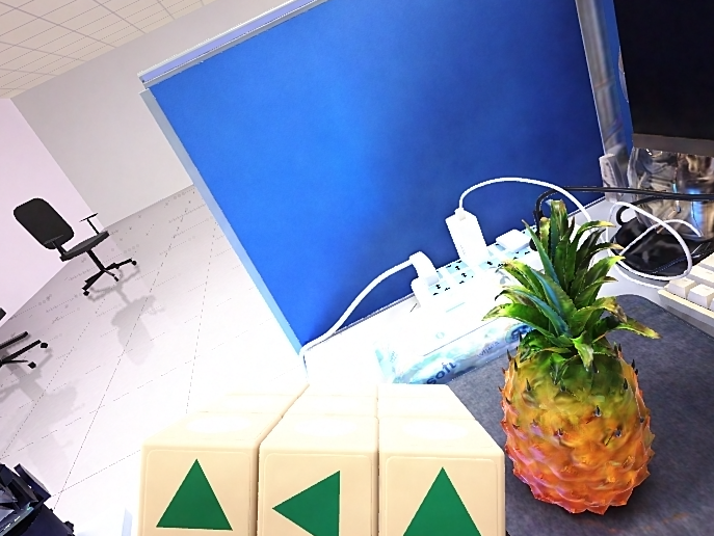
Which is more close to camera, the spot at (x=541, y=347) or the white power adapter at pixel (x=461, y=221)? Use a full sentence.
Comparing how far the spot at (x=541, y=347) and the white power adapter at pixel (x=461, y=221) are from the camera, the nearer is the spot at (x=541, y=347).
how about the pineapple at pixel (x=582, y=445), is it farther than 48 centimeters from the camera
nope
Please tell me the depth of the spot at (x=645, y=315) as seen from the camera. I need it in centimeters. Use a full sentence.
The spot at (x=645, y=315) has a depth from the camera of 46.7 centimeters.
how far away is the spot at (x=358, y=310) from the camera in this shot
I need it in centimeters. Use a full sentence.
The distance between the lens and the spot at (x=358, y=310) is 72.8 centimeters.
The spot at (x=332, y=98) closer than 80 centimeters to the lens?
yep
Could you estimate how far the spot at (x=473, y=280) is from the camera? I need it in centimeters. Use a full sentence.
The spot at (x=473, y=280) sits 61.2 centimeters from the camera.
